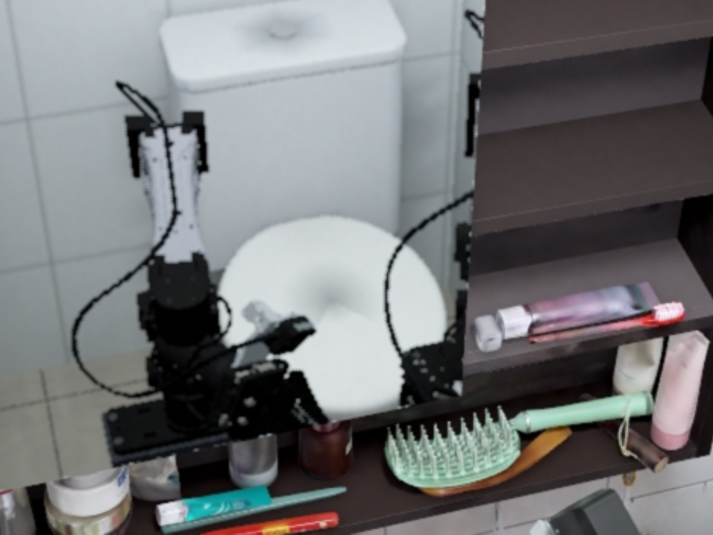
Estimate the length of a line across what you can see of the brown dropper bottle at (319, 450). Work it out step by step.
Physical span ≈ 4.8 cm
Opposite edges: (299, 452), (351, 448)
Span in pixels = √((351 − 299)² + (452 − 448)²) = 52 px
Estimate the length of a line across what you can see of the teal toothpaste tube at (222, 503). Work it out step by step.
Physical span ≈ 8.2 cm
Opposite edges: (183, 510), (269, 495)
Span in pixels = √((269 − 183)² + (510 − 495)²) = 87 px
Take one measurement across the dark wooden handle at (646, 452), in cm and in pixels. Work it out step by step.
Physical span ≈ 4.6 cm
Opposite edges: (627, 436), (664, 467)
Span in pixels = √((664 − 627)² + (467 − 436)²) = 48 px
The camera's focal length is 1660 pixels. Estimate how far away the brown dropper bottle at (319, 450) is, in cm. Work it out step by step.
Depth = focal length × physical span / span in pixels = 1660 × 4.8 / 52 = 153.2 cm
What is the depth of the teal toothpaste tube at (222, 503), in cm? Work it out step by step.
Depth = focal length × physical span / span in pixels = 1660 × 8.2 / 87 = 156.5 cm
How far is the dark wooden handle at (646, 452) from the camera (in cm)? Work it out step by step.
Depth = focal length × physical span / span in pixels = 1660 × 4.6 / 48 = 159.1 cm
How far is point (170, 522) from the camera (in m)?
1.480
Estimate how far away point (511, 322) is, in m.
1.433
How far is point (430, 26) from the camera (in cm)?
117.2
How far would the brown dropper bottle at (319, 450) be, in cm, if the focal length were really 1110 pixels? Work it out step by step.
Depth = focal length × physical span / span in pixels = 1110 × 4.8 / 52 = 102.5 cm
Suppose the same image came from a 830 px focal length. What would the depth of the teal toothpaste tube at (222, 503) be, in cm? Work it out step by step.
Depth = focal length × physical span / span in pixels = 830 × 8.2 / 87 = 78.2 cm
